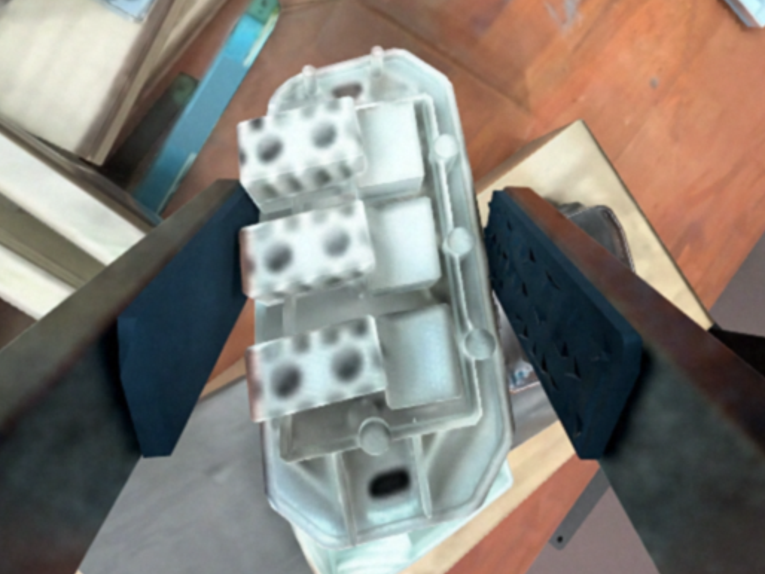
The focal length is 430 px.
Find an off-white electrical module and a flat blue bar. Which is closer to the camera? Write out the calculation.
Off-white electrical module: pixel (413, 451), depth ≈ 8.5 cm
Flat blue bar: pixel (203, 119), depth ≈ 24.3 cm
Compare the depths: 8.5 < 24.3
Closer to the camera: off-white electrical module
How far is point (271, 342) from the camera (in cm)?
7.0
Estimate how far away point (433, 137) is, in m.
0.09
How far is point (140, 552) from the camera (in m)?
0.18
